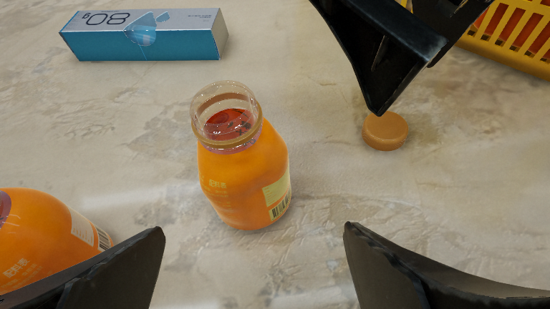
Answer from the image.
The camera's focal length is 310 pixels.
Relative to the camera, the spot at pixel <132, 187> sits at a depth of 27.9 cm.
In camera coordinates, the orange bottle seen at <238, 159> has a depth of 17.7 cm.
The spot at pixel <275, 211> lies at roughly 23.0 cm from the camera.
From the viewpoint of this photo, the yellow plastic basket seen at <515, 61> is 31.5 cm away.
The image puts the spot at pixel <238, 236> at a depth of 24.3 cm.
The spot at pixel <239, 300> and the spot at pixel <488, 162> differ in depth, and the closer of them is the spot at pixel <239, 300>.
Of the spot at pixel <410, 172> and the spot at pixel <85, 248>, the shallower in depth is the spot at pixel <85, 248>.
